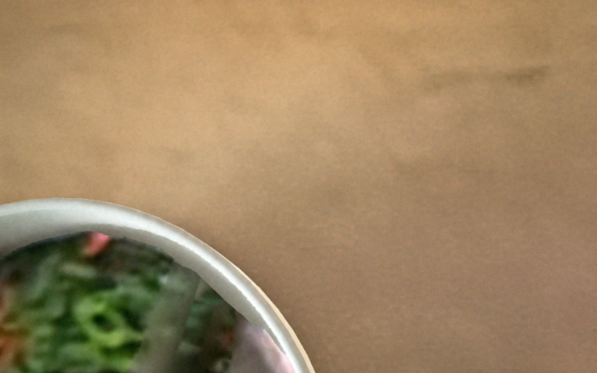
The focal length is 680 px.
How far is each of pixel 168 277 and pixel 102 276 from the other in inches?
0.77

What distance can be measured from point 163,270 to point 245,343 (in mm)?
27

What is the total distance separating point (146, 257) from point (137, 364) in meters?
0.026

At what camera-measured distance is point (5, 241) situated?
18.8 centimetres

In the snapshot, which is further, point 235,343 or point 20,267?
point 20,267

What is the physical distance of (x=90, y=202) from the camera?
166 millimetres

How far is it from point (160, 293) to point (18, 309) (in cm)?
4.1

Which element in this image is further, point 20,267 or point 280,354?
point 20,267

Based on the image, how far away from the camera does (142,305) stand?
16.8 cm

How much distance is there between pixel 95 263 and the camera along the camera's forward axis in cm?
17.8

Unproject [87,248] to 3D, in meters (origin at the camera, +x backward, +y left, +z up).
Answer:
(-0.180, 0.056, -0.016)

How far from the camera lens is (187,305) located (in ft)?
0.542

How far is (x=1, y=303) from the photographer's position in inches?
7.12

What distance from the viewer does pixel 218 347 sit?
16.4cm

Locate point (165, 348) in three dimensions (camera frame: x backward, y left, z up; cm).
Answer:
(-16.4, 3.2, -3.9)

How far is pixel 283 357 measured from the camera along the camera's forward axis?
15.6cm

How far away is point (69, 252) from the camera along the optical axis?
7.15 inches

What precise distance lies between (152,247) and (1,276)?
4.6cm

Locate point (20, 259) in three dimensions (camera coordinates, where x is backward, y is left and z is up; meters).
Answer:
(-0.185, 0.075, -0.020)
